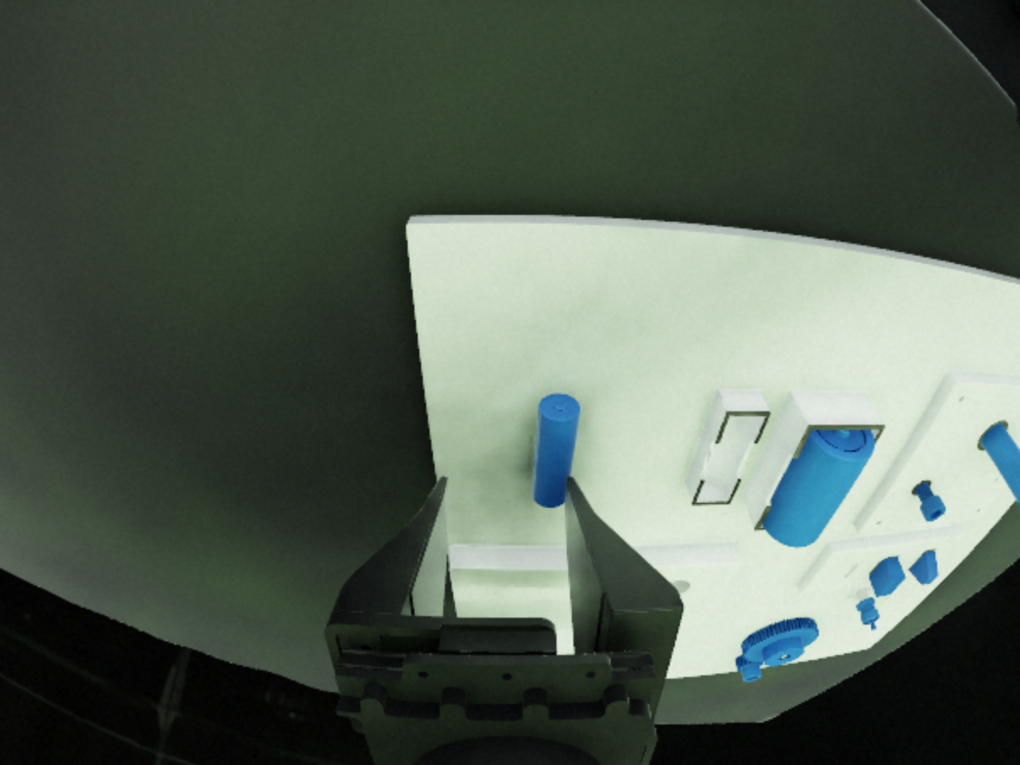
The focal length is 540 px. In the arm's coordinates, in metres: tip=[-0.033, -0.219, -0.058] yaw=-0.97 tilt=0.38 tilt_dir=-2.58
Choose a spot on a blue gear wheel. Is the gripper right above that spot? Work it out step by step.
Blue gear wheel: pixel (794, 635)
Spot straight below the gripper: (507, 459)
Offset right in the picture ≈ 0.212 m
Offset up in the picture ≈ -0.188 m
Picture right, in the arm's axes = (cos(yaw), sin(yaw)) = (cos(-0.97), sin(-0.97)) = (0.565, -0.825)
Picture up, in the arm's axes = (-sin(yaw), cos(yaw)) = (0.825, 0.565)
Move = offset right × picture right + offset up × picture up = 0.212 × (0.565, -0.825) + (-0.188) × (0.825, 0.565) = (-0.035, -0.281) m
Target = tip + move = (-0.033, -0.219) + (-0.035, -0.281) = (-0.068, -0.500) m
Distance to move = √((-0.035)² + (-0.281)²) = 0.283 m
Lined up (within 0.02 m)? 0.283 ≥ 0.02, so no
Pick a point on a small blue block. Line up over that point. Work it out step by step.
Small blue block: pixel (883, 572)
Spot straight below the gripper: (507, 459)
Offset right in the picture ≈ 0.234 m
Offset up in the picture ≈ -0.092 m
Picture right, in the arm's axes = (cos(yaw), sin(yaw)) = (cos(-0.97), sin(-0.97)) = (0.565, -0.825)
Picture up, in the arm's axes = (-sin(yaw), cos(yaw)) = (0.825, 0.565)
Move = offset right × picture right + offset up × picture up = 0.234 × (0.565, -0.825) + (-0.092) × (0.825, 0.565) = (0.056, -0.245) m
Target = tip + move = (-0.033, -0.219) + (0.056, -0.245) = (0.023, -0.464) m
Distance to move = √(0.056² + (-0.245)²) = 0.251 m
Lined up to begin with (within 0.02 m)? 0.251 ≥ 0.02, so no
